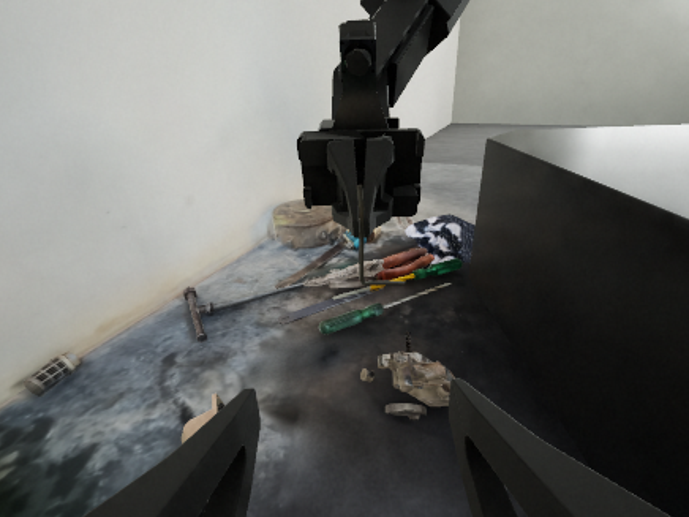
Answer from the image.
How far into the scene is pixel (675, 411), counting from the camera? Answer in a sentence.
The depth is 7.9 inches.

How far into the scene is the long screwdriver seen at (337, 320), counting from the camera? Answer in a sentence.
The depth is 19.9 inches.

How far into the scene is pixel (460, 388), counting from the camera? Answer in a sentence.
The depth is 3.7 inches.

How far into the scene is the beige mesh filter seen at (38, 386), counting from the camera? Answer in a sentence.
The depth is 16.5 inches.

